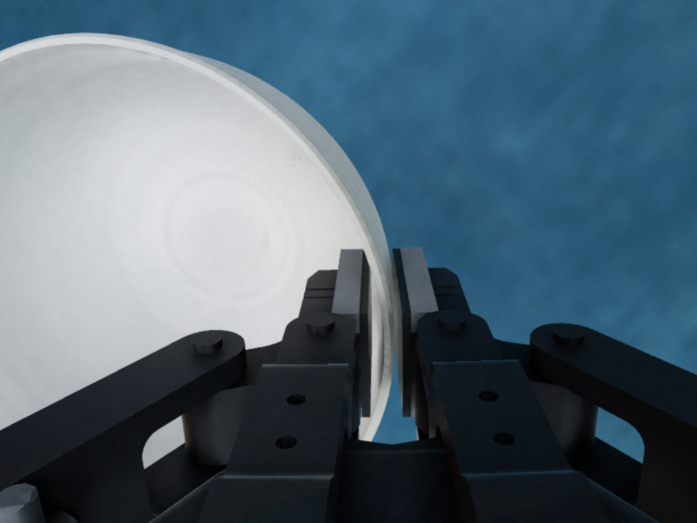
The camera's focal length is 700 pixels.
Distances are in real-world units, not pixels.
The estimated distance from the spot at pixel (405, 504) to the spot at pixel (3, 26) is 28.5 centimetres.
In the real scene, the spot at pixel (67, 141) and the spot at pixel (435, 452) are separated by 13.8 centimetres, point to point.
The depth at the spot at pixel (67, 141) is 18.2 centimetres.
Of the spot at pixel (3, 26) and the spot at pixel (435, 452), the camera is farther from the spot at pixel (3, 26).
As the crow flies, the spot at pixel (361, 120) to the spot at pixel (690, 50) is 12.2 centimetres.
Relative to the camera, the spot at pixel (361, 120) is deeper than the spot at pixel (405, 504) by 19.8 centimetres.
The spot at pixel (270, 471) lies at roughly 7.6 centimetres from the camera.
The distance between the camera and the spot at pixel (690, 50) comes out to 24.7 centimetres.
